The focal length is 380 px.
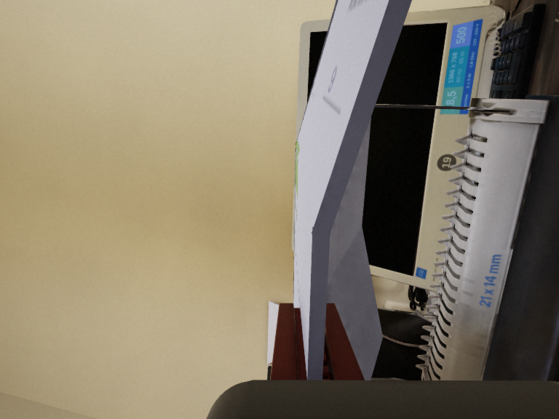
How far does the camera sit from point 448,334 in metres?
0.432

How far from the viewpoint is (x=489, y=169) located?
1.199 ft

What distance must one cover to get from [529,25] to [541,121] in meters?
0.159

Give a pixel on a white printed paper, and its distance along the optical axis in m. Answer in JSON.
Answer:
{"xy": [319, 147], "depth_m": 0.078}

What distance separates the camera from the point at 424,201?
25.44 inches

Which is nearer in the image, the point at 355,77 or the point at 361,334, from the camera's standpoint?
the point at 355,77

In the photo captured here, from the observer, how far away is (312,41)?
2.269 ft

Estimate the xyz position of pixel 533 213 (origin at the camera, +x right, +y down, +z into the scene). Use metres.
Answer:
(0.224, 0.004, 0.338)

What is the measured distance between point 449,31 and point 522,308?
423mm

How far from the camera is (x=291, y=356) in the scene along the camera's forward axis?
82mm

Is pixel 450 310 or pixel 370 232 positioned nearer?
pixel 450 310

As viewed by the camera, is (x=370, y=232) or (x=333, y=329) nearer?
(x=333, y=329)

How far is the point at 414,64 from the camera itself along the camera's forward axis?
1.992 ft

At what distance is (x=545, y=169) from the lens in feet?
1.066

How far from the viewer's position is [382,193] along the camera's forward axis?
683 mm

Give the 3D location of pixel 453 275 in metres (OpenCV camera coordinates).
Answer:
(0.188, 0.071, 0.415)

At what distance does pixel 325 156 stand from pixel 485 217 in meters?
0.363

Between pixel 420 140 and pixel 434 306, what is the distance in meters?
0.287
